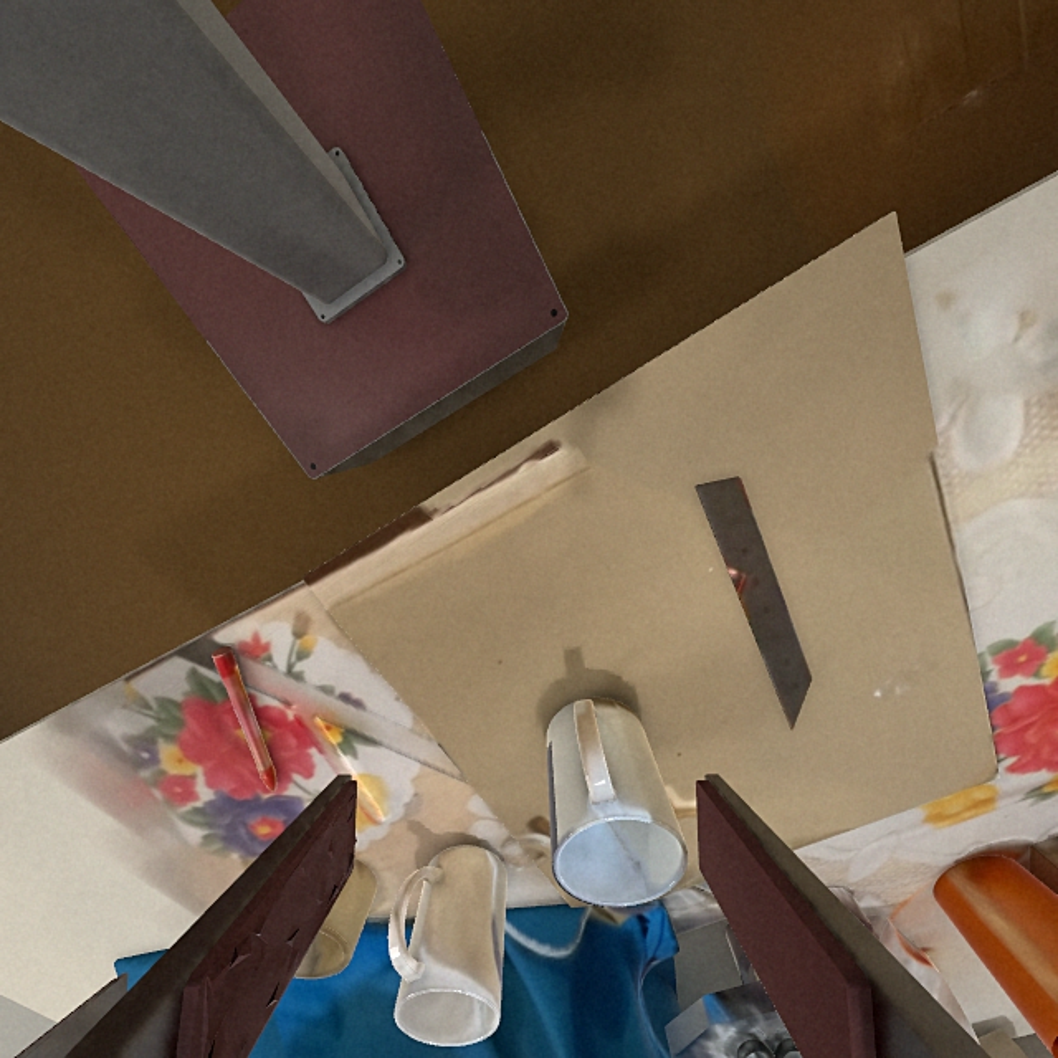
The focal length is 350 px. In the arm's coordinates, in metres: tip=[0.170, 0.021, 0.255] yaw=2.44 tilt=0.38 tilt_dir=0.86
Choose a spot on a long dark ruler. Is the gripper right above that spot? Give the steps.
Long dark ruler: pixel (744, 561)
Where the gripper would land: (529, 560)
Offset right in the picture ~ 0.154 m
Offset up in the picture ~ 0.001 m
Picture right, in the arm's axes = (cos(yaw), sin(yaw)) = (cos(2.44), sin(2.44)) = (-0.764, 0.645)
Picture up, in the arm's axes = (-sin(yaw), cos(yaw)) = (-0.645, -0.764)
Move = offset right * picture right + offset up * picture up = 0.154 * (-0.764, 0.645) + 0.001 * (-0.645, -0.764) = (-0.118, 0.099) m
New position = tip + move = (0.170, 0.021) + (-0.118, 0.099) = (0.052, 0.120) m
Length of the move = sqrt((-0.118)**2 + 0.099**2) = 0.154 m
Lined up (within 0.02 m)? 0.154 >= 0.02, so no
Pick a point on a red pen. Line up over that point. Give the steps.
Red pen: pixel (253, 733)
Where the gripper would land: (529, 560)
Offset right in the picture ~ -0.232 m
Offset up in the picture ~ -0.154 m
Picture right, in the arm's axes = (cos(yaw), sin(yaw)) = (cos(2.44), sin(2.44)) = (-0.764, 0.645)
Picture up, in the arm's axes = (-sin(yaw), cos(yaw)) = (-0.645, -0.764)
Move = offset right * picture right + offset up * picture up = -0.232 * (-0.764, 0.645) + (-0.154) * (-0.645, -0.764) = (0.277, -0.032) m
New position = tip + move = (0.170, 0.021) + (0.277, -0.032) = (0.447, -0.011) m
Length of the move = sqrt(0.277**2 + (-0.032)**2) = 0.279 m
Lined up before moving (within 0.02 m)? 0.279 >= 0.02, so no
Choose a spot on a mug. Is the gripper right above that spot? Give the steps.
Mug: pixel (612, 754)
Where the gripper would land: (529, 560)
Offset right in the picture ~ 0.055 m
Offset up in the picture ~ -0.117 m
Picture right, in the arm's axes = (cos(yaw), sin(yaw)) = (cos(2.44), sin(2.44)) = (-0.764, 0.645)
Picture up, in the arm's axes = (-sin(yaw), cos(yaw)) = (-0.645, -0.764)
Move = offset right * picture right + offset up * picture up = 0.055 * (-0.764, 0.645) + (-0.117) * (-0.645, -0.764) = (0.033, 0.125) m
New position = tip + move = (0.170, 0.021) + (0.033, 0.125) = (0.203, 0.146) m
Length of the move = sqrt(0.033**2 + 0.125**2) = 0.129 m
Lined up (within 0.02 m)? 0.129 >= 0.02, so no
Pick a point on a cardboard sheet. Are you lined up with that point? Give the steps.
Cardboard sheet: pixel (853, 445)
Where the gripper would land: (529, 560)
Offset right in the picture ~ 0.212 m
Offset up in the picture ~ 0.081 m
Picture right, in the arm's axes = (cos(yaw), sin(yaw)) = (cos(2.44), sin(2.44)) = (-0.764, 0.645)
Picture up, in the arm's axes = (-sin(yaw), cos(yaw)) = (-0.645, -0.764)
Move = offset right * picture right + offset up * picture up = 0.212 * (-0.764, 0.645) + 0.081 * (-0.645, -0.764) = (-0.214, 0.075) m
New position = tip + move = (0.170, 0.021) + (-0.214, 0.075) = (-0.044, 0.096) m
Length of the move = sqrt((-0.214)**2 + 0.075**2) = 0.227 m
Lined up (within 0.02 m)? 0.227 >= 0.02, so no
